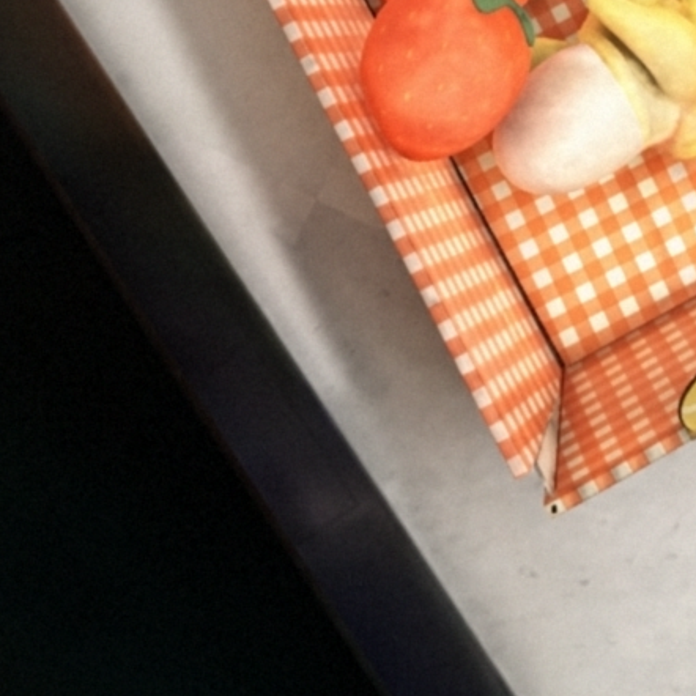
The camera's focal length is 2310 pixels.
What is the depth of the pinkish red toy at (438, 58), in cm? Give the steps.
Actual size ≈ 4.8 cm
Endpoints: (385, 4), (501, 121)
Size in the image = √((501 − 385)² + (121 − 4)²) = 165 px
Depth = focal length × actual size ÷ size in the image = 2310 × 4.8 ÷ 165 = 67.2 cm
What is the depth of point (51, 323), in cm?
64.9
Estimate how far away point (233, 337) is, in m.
0.731
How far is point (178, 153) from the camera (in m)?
0.753
